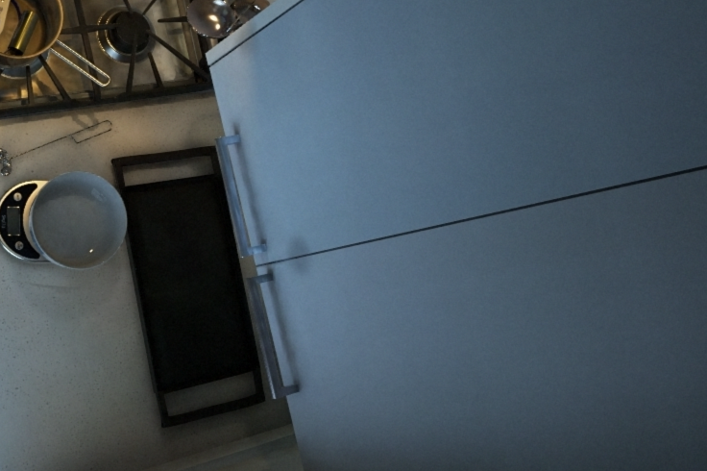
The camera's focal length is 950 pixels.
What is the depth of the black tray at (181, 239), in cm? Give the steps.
Physical size ≈ 52.2 cm
Edge pixels: (164, 151), (213, 416)
Size in the image = √((213 − 164)² + (416 − 151)²) = 269 px
Depth = focal length × physical size ÷ size in the image = 950 × 52.2 ÷ 269 = 184.3 cm
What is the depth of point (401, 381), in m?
1.105
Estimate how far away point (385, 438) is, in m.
1.154
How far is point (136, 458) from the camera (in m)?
1.773
